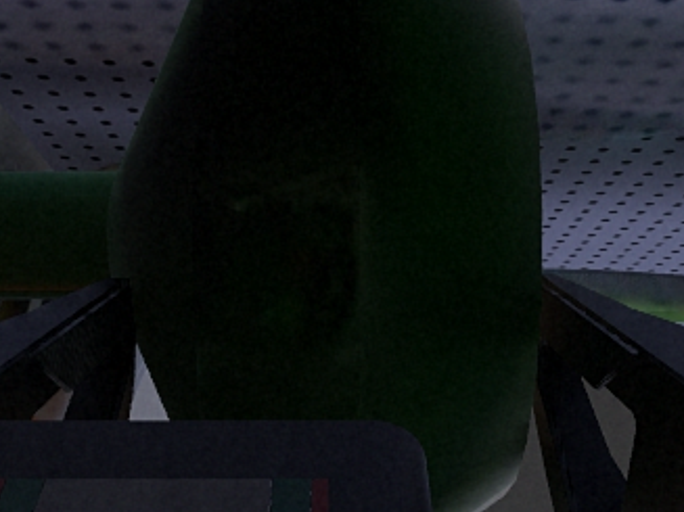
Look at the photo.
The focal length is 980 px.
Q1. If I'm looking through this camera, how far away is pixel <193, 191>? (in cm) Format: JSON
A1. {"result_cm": 14.8}

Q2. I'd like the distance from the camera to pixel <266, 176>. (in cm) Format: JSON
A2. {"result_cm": 14.4}

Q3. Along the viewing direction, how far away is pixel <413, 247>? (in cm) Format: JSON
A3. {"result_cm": 14.4}

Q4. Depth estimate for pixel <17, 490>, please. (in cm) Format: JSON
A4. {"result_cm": 9.5}

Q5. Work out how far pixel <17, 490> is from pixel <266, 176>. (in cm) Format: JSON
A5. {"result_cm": 6.3}

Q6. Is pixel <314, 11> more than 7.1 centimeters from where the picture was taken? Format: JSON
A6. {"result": true}

